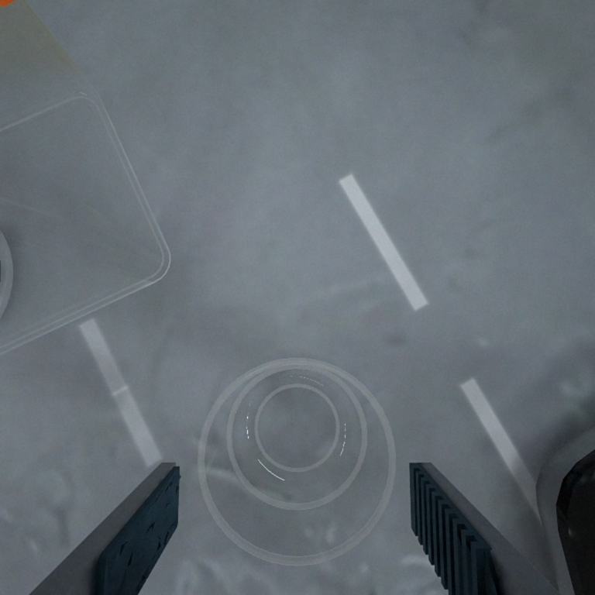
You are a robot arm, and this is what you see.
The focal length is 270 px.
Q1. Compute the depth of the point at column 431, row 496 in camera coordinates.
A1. 3.6 inches

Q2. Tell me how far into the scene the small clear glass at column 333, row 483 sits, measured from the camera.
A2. 5.6 inches

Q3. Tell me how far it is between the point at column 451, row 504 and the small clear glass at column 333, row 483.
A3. 2.9 inches

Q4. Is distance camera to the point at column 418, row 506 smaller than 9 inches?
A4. yes

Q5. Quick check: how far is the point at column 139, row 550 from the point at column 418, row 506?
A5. 3.6 inches

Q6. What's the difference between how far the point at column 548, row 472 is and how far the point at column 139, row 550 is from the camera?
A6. 2.3 inches

